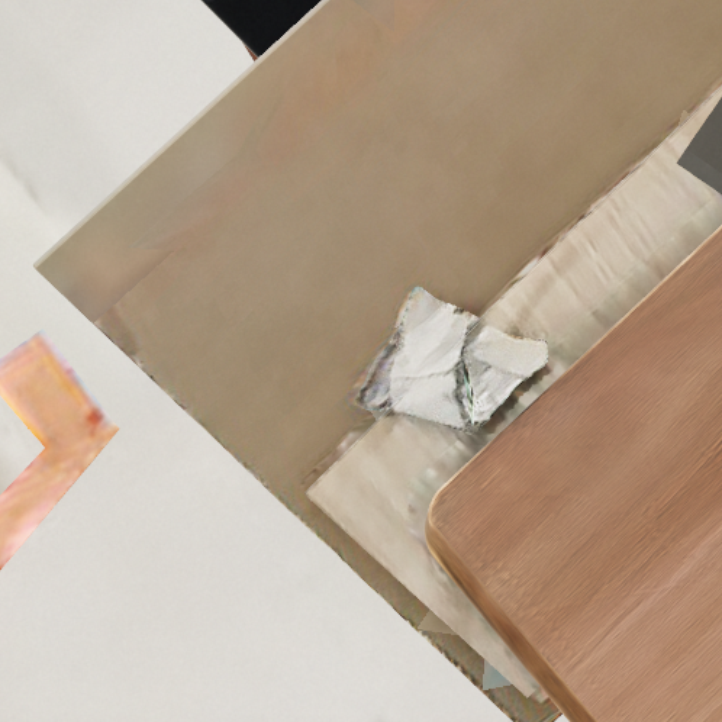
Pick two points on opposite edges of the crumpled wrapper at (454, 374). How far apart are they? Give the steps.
True size ≈ 4.9 cm
Edge pixels: (387, 345), (507, 397)
Size in pixels = √((507 − 387)² + (397 − 345)²) = 131 px
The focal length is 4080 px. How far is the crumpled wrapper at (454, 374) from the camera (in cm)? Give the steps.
Distance = focal length × true size / size in pixels = 4080 × 4.9 / 131 = 152.6 cm
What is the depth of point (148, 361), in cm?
140.1
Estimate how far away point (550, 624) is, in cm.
140.5
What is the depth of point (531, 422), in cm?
145.2
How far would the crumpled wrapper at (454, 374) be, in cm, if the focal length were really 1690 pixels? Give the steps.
Distance = focal length × true size / size in pixels = 1690 × 4.9 / 131 = 63.2 cm
